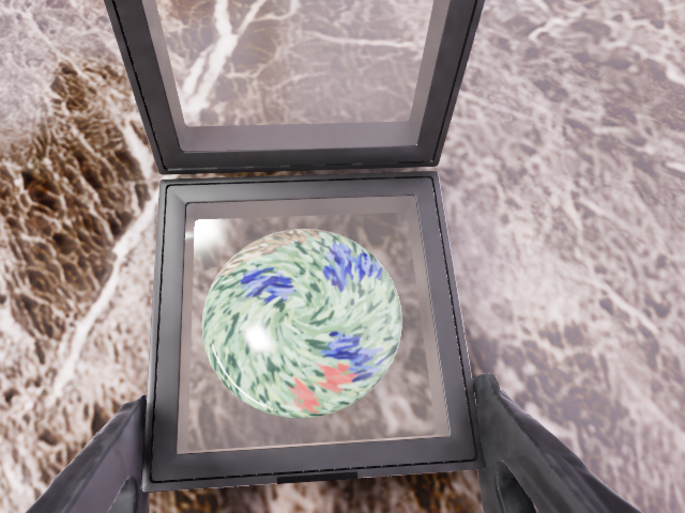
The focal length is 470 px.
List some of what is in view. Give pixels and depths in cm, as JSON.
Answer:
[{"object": "black brooch case", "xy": [427, 421], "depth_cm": 9.9}]

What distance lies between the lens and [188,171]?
11.1 centimetres

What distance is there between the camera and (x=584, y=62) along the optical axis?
0.167 m

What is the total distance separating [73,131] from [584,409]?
16.9cm

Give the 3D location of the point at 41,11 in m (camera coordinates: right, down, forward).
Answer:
(-0.106, -0.086, 0.159)

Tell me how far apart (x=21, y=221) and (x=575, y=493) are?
149 millimetres

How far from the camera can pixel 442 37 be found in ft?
0.305

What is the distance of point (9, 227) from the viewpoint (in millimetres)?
131

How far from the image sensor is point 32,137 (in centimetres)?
14.2

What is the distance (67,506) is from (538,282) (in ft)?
0.403

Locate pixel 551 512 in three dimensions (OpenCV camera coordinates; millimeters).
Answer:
(33, 40, 75)

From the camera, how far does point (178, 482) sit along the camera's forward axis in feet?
0.295

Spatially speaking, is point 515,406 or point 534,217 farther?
point 534,217

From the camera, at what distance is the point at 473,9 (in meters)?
0.089

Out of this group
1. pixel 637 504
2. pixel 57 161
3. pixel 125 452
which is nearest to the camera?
pixel 125 452

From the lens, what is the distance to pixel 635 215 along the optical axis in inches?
5.79

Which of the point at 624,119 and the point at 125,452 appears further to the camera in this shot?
the point at 624,119

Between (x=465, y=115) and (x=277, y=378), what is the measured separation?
0.355 feet
